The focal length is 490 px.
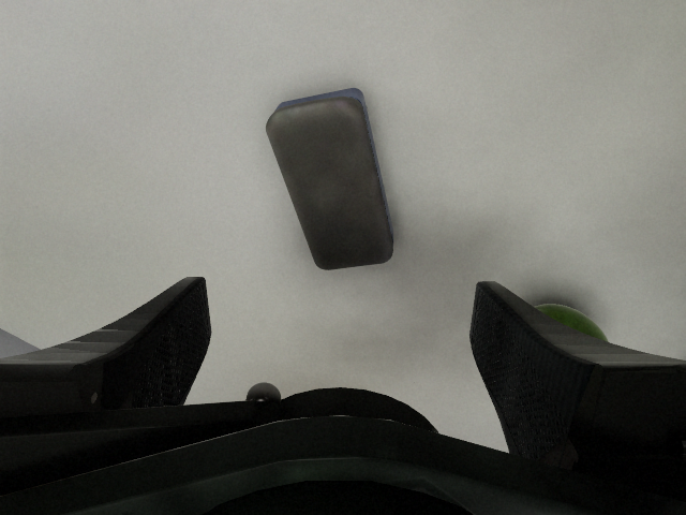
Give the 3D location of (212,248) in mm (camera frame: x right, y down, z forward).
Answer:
(-97, -7, 365)

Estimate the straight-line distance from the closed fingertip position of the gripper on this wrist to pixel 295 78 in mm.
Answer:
169

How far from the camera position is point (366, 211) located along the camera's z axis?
0.295 metres

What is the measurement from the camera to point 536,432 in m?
0.109

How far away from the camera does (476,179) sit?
305 millimetres

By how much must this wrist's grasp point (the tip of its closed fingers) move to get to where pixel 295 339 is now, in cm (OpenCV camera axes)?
(-4.0, 5.2, 26.2)

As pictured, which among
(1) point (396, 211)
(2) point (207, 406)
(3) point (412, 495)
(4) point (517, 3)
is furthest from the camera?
(1) point (396, 211)

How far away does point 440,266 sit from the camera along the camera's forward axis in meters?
0.352

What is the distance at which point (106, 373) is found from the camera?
0.093 meters

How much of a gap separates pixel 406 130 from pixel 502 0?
0.267ft

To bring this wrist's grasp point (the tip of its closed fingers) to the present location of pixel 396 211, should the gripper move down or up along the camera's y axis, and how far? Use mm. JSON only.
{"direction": "up", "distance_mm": 48}

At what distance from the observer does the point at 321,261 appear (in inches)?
12.77

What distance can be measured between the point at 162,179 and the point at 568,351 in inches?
11.59

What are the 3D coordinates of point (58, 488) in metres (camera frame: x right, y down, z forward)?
(-0.041, 0.033, 0.071)

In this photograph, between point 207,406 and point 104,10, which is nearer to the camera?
point 207,406

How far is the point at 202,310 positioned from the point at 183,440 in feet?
0.239

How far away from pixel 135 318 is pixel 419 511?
0.088 metres

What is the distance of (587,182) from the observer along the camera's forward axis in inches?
11.72

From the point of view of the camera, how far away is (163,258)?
377mm

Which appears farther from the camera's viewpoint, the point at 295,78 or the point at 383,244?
the point at 383,244

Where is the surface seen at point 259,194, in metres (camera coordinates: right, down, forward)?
(-0.056, -0.042, 0.330)

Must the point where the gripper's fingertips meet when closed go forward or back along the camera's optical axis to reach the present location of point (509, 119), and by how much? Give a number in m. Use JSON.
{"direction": "forward", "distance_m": 0.119}

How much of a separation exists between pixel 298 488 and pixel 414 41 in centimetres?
24.5

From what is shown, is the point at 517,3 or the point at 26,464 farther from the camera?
the point at 517,3

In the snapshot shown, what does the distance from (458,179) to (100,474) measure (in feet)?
0.888

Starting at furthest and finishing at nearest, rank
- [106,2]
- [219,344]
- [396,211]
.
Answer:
[219,344]
[396,211]
[106,2]

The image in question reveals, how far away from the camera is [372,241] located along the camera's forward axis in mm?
309
